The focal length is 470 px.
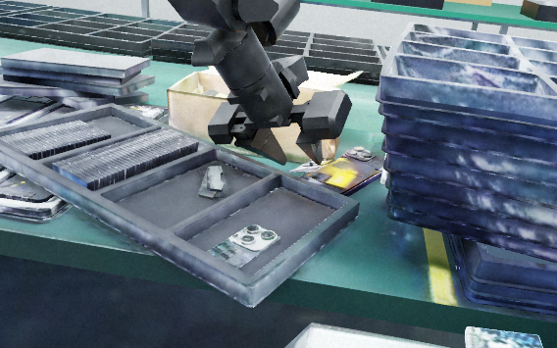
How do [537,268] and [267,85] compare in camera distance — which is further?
[267,85]

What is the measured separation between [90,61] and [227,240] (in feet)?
1.540

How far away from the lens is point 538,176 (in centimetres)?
40.1

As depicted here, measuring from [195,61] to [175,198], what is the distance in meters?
0.159

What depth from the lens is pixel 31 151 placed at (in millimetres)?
578

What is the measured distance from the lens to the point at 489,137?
404mm

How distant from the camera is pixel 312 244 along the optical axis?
473 mm

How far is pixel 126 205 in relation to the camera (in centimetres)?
52.8

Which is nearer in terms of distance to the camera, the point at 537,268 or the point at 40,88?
the point at 537,268

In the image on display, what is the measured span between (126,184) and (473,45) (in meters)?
0.473

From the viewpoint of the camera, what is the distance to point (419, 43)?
564mm

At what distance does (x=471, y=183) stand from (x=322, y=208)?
0.190m

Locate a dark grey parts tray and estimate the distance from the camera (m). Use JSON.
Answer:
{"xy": [247, 199], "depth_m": 0.549}

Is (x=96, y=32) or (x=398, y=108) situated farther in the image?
(x=96, y=32)

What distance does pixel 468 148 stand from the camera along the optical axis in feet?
1.347

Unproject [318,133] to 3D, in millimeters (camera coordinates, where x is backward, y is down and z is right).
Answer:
(-533, -45, 45)

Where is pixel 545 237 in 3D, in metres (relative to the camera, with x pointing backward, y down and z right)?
(-0.415, 0.058, 0.242)

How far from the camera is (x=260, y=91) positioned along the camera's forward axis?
20.65 inches
